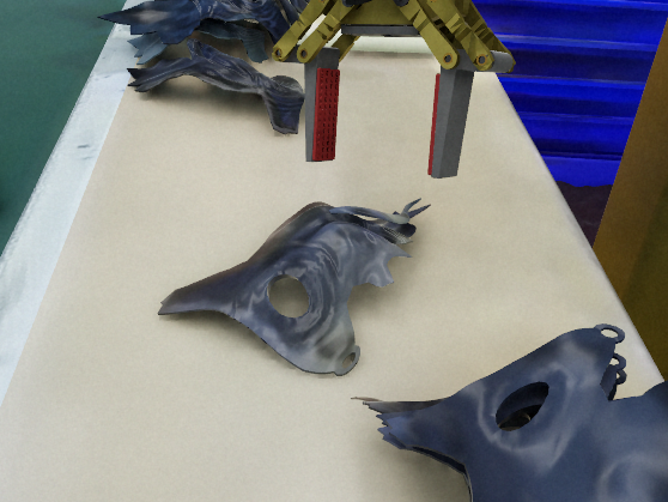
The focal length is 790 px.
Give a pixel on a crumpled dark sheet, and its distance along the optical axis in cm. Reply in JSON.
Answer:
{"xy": [285, 107], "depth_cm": 62.3}

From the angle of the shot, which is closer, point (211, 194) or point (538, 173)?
point (211, 194)

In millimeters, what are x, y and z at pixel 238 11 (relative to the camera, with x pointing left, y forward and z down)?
(85, 704, -213)

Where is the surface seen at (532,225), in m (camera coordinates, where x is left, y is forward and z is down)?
(-0.134, 0.532, -0.017)

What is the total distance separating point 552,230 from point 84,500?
343 millimetres

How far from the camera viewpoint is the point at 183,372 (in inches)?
15.49

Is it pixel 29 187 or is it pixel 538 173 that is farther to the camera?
pixel 538 173

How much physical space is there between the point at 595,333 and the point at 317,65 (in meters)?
0.241

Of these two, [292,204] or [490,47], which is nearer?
[490,47]

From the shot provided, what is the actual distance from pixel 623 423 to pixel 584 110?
1.610 meters

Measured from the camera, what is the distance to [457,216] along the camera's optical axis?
1.756 ft

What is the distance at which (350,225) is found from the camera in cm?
45.1

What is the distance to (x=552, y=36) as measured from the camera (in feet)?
5.508

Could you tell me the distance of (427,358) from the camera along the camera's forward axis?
41.6cm

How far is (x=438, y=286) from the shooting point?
0.468m

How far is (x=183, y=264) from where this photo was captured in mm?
467

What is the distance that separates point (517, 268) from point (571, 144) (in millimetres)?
1460

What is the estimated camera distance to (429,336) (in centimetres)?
43.1
